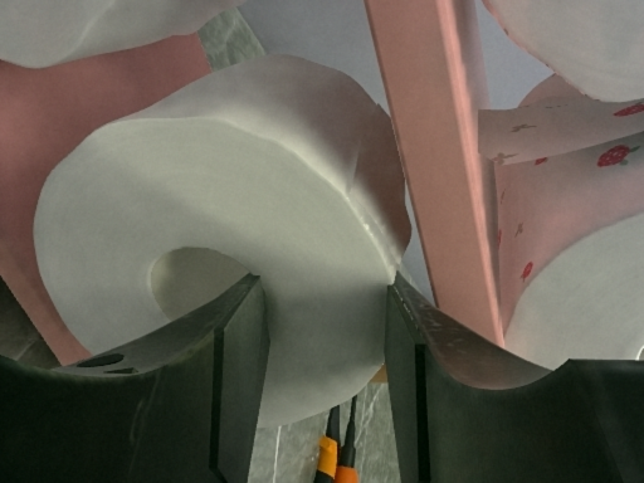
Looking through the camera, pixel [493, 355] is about 3.0 inches away.
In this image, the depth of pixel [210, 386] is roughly 3.5 inches.
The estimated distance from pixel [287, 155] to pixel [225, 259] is 3.2 inches.
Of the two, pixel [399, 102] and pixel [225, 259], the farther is pixel [225, 259].
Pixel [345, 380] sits 5.7 inches from the camera.
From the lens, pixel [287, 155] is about 4.4 inches away.
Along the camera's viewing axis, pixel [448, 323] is 3.7 inches out.
